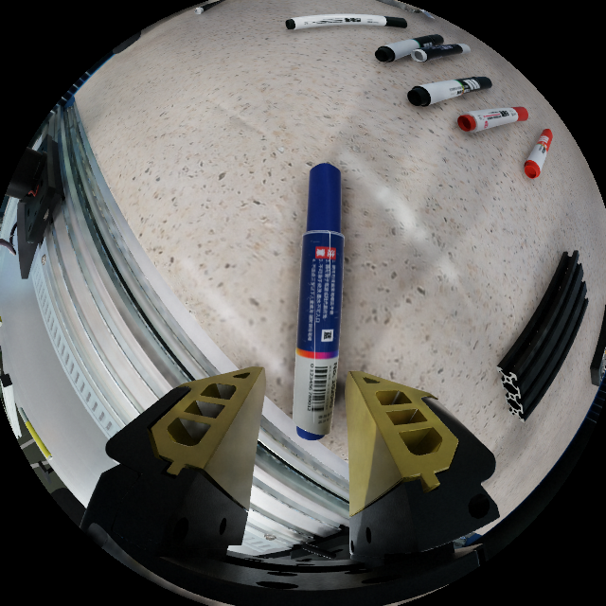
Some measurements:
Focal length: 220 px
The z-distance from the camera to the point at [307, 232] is 9 cm.
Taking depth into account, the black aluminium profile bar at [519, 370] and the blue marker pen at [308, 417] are 13 cm apart.
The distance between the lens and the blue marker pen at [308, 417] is 9 cm.
